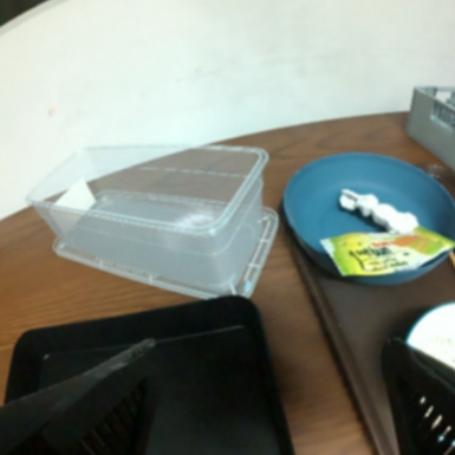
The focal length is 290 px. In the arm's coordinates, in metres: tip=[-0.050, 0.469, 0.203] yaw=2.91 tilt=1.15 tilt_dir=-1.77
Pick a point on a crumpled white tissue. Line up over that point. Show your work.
Crumpled white tissue: pixel (381, 213)
Going straight down, the gripper lands at: (286, 420)
Gap right in the image ~ 0.112 m
Gap up in the image ~ 0.198 m
Image right, in the arm's axes = (cos(yaw), sin(yaw)) = (cos(2.91), sin(2.91)) = (-0.973, 0.230)
Image up, in the arm's axes = (-sin(yaw), cos(yaw)) = (-0.230, -0.973)
Move = gap right * image right + gap up * image up = 0.112 * (-0.973, 0.230) + 0.198 * (-0.230, -0.973) = (-0.155, -0.167) m
Goal = tip + move = (-0.050, 0.469) + (-0.155, -0.167) = (-0.205, 0.302) m
Distance to move = sqrt((-0.155)**2 + (-0.167)**2) = 0.228 m
Lined up before the move (within 0.02 m)? 0.228 >= 0.02, so no
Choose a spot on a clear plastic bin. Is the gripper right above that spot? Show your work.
Clear plastic bin: pixel (154, 202)
Going straight down, the gripper lands at: (286, 420)
Gap right in the image ~ -0.185 m
Gap up in the image ~ 0.282 m
Image right, in the arm's axes = (cos(yaw), sin(yaw)) = (cos(2.91), sin(2.91)) = (-0.973, 0.230)
Image up, in the arm's axes = (-sin(yaw), cos(yaw)) = (-0.230, -0.973)
Move = gap right * image right + gap up * image up = -0.185 * (-0.973, 0.230) + 0.282 * (-0.230, -0.973) = (0.115, -0.317) m
Goal = tip + move = (-0.050, 0.469) + (0.115, -0.317) = (0.065, 0.152) m
Distance to move = sqrt(0.115**2 + (-0.317)**2) = 0.337 m
Lined up (within 0.02 m)? 0.337 >= 0.02, so no
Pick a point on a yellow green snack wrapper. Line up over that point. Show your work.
Yellow green snack wrapper: pixel (397, 257)
Going straight down, the gripper lands at: (286, 420)
Gap right in the image ~ 0.100 m
Gap up in the image ~ 0.116 m
Image right, in the arm's axes = (cos(yaw), sin(yaw)) = (cos(2.91), sin(2.91)) = (-0.973, 0.230)
Image up, in the arm's axes = (-sin(yaw), cos(yaw)) = (-0.230, -0.973)
Move = gap right * image right + gap up * image up = 0.100 * (-0.973, 0.230) + 0.116 * (-0.230, -0.973) = (-0.124, -0.090) m
Goal = tip + move = (-0.050, 0.469) + (-0.124, -0.090) = (-0.174, 0.379) m
Distance to move = sqrt((-0.124)**2 + (-0.090)**2) = 0.153 m
Lined up before the move (within 0.02 m)? 0.153 >= 0.02, so no
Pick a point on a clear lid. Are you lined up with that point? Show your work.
Clear lid: pixel (271, 219)
Going straight down, the gripper lands at: (286, 420)
Gap right in the image ~ -0.013 m
Gap up in the image ~ 0.239 m
Image right, in the arm's axes = (cos(yaw), sin(yaw)) = (cos(2.91), sin(2.91)) = (-0.973, 0.230)
Image up, in the arm's axes = (-sin(yaw), cos(yaw)) = (-0.230, -0.973)
Move = gap right * image right + gap up * image up = -0.013 * (-0.973, 0.230) + 0.239 * (-0.230, -0.973) = (-0.042, -0.236) m
Goal = tip + move = (-0.050, 0.469) + (-0.042, -0.236) = (-0.092, 0.233) m
Distance to move = sqrt((-0.042)**2 + (-0.236)**2) = 0.240 m
Lined up (within 0.02 m)? 0.240 >= 0.02, so no
